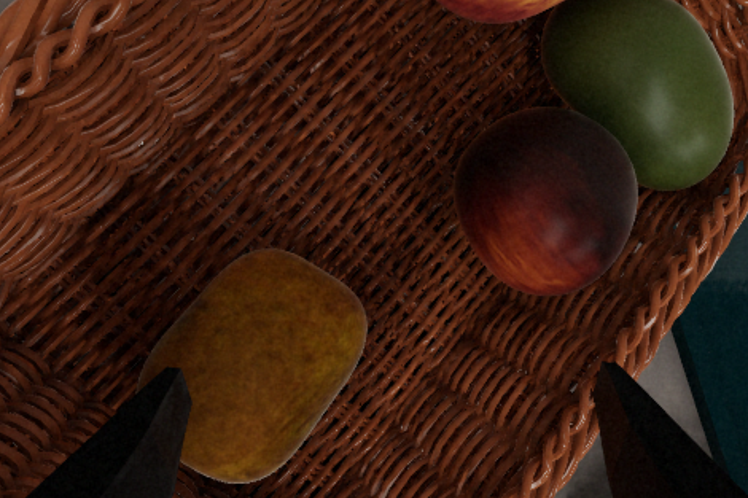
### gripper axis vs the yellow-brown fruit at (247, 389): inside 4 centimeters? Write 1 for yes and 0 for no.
0

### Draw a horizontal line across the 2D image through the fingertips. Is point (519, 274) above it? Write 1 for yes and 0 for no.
1.

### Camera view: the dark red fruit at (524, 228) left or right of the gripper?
Right.

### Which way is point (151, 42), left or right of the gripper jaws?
Left.

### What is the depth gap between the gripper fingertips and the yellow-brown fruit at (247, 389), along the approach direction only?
3.0 centimeters.

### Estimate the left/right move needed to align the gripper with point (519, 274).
3.8 centimeters to the right.

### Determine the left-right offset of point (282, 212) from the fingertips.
4.1 centimeters to the left.

